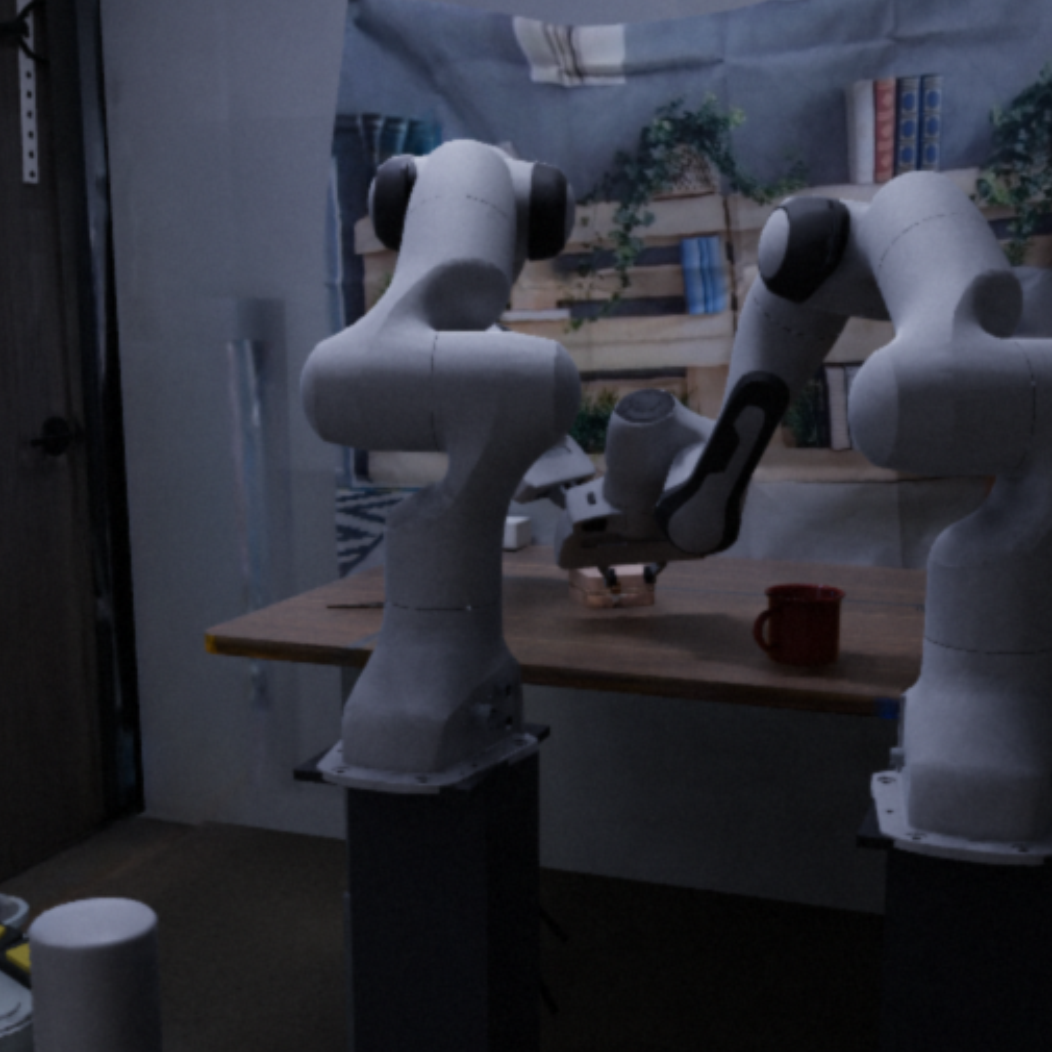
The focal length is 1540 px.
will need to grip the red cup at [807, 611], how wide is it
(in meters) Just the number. 0.10
